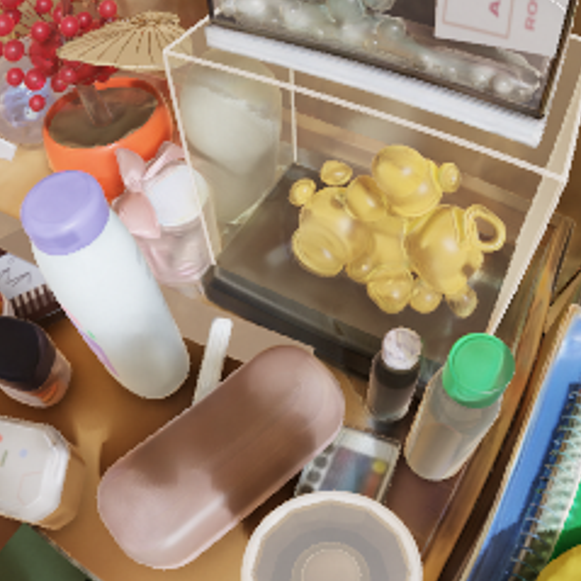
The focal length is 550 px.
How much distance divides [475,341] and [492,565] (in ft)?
0.329

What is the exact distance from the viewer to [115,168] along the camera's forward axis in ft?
1.343

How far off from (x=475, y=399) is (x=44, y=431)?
0.239 m

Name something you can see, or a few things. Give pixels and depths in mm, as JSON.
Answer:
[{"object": "glasses case", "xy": [222, 467], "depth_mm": 288}, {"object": "small dark bottle", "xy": [399, 387], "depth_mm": 293}]

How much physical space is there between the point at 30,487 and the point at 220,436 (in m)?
0.116

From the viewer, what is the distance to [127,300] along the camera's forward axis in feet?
0.878

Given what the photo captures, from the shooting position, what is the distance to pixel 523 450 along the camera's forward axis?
233mm

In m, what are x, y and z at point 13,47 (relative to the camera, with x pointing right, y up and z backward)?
(-0.208, 0.172, -0.344)

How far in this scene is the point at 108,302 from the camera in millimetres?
260

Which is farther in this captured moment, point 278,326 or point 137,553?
point 278,326

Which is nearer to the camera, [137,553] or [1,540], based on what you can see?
[137,553]

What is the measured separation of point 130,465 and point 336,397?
124 mm

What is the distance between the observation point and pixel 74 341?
0.385 metres

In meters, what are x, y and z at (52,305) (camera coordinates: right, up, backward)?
(-0.177, -0.014, -0.386)

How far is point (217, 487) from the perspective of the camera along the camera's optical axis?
11.16 inches

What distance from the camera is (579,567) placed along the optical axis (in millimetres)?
174

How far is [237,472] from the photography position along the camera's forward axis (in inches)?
11.33
